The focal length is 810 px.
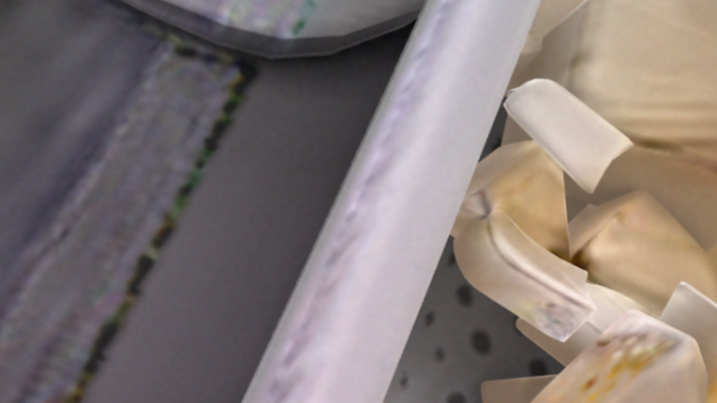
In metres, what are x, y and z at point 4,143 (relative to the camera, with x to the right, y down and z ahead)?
(-0.063, -0.010, 0.143)

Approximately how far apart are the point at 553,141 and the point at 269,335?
0.209 feet

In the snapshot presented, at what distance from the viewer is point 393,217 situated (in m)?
0.107

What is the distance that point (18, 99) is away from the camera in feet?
0.476

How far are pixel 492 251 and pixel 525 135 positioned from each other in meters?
0.035

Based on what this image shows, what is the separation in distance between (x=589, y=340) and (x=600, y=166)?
3.0cm

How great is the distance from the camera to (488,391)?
152 millimetres

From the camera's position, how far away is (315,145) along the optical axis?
0.533 feet

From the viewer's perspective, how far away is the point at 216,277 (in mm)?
150

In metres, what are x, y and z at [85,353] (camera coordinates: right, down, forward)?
(-0.047, 0.026, 0.139)

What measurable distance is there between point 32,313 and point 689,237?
116 mm

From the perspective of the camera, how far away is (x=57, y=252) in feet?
0.464

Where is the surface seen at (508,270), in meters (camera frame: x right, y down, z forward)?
(0.022, 0.010, 0.118)

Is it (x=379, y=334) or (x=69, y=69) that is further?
(x=69, y=69)

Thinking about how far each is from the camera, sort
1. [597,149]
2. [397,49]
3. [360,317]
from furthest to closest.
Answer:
1. [397,49]
2. [597,149]
3. [360,317]

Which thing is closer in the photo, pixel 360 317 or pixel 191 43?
pixel 360 317

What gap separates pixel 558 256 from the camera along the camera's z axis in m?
0.136

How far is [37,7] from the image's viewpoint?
0.493 feet

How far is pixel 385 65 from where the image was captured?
0.172m

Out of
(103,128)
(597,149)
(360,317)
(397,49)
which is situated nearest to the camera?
(360,317)

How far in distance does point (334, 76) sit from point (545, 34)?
4.3cm

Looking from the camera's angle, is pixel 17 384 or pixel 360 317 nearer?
pixel 360 317

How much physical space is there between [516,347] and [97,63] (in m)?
0.098
